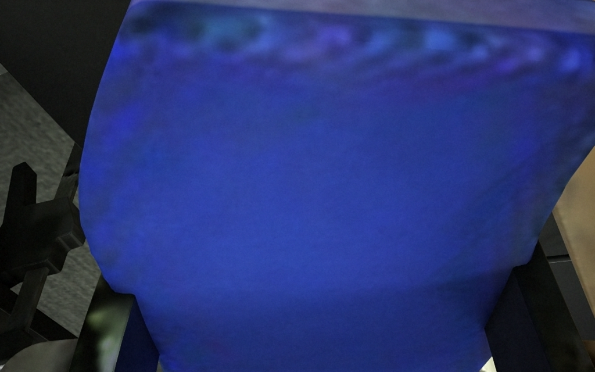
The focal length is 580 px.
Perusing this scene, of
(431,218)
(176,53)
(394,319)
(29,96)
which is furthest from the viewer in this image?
(29,96)

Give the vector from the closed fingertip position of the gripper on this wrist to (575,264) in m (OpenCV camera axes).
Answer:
(0.102, 0.022, 0.103)

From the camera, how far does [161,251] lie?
0.290 ft

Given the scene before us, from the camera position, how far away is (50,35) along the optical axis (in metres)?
0.442

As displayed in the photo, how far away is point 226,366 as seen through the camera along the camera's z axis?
11.7 cm

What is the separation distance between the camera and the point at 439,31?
6.8cm

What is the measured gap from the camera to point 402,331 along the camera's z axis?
114 millimetres

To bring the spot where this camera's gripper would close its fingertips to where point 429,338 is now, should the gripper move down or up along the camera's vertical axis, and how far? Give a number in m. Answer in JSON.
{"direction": "down", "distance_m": 0.023}

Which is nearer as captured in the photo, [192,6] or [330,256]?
[192,6]

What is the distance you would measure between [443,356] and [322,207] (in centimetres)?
5.9

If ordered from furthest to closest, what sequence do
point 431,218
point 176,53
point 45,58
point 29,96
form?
point 29,96 → point 45,58 → point 431,218 → point 176,53

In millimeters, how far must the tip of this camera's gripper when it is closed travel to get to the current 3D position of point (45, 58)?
408

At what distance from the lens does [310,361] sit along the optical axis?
11.9 centimetres

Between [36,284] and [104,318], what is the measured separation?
16.15 inches

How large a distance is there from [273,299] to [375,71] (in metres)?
0.048

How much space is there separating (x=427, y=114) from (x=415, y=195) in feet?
0.050

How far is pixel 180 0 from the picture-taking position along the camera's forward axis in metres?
0.066

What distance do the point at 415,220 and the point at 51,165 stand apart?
1.606 m

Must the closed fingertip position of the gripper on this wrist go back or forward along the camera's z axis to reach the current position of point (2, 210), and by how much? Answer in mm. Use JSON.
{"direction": "forward", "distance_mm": 1547}

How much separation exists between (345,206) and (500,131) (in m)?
0.024

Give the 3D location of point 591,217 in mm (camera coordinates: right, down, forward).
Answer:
(102, 11, 201)

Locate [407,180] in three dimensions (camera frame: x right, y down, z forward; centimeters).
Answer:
(1.5, -0.1, 8.2)

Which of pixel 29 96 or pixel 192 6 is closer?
pixel 192 6

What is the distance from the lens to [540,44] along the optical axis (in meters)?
0.069

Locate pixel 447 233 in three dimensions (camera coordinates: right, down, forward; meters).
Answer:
(0.024, 0.007, 0.091)

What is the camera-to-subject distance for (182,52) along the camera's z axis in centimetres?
6.4
